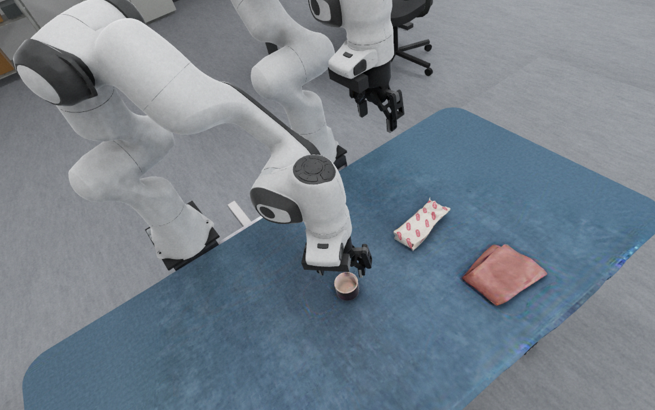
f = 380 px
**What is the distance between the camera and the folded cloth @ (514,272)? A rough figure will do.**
about 0.88m

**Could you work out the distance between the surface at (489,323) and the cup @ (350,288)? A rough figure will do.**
about 0.32m

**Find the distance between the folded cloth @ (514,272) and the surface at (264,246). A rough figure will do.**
about 0.64m

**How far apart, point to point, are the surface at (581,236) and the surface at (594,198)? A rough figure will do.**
about 0.14m

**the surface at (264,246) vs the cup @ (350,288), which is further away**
the surface at (264,246)

